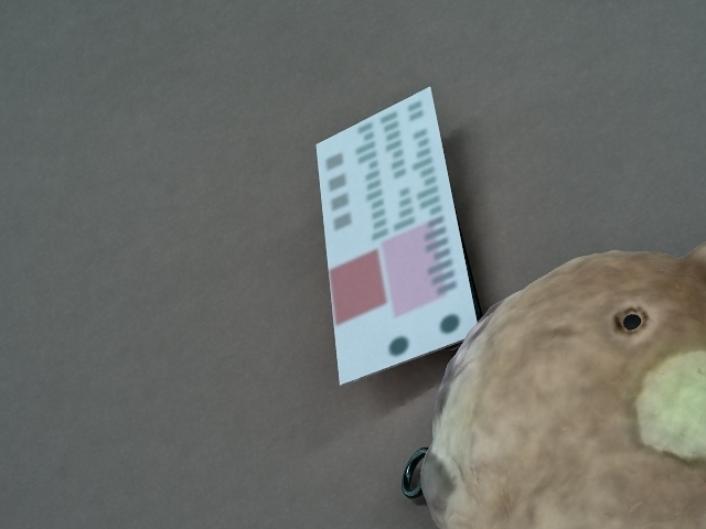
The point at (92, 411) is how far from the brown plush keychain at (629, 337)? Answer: 16.6 cm.
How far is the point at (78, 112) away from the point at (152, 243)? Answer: 5.9 cm.
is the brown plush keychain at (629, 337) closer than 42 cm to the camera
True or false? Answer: False.
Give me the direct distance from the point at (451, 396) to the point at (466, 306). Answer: 6.1 cm.
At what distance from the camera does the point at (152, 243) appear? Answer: 71.3 cm.
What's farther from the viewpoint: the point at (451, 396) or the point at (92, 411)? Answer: The point at (92, 411).
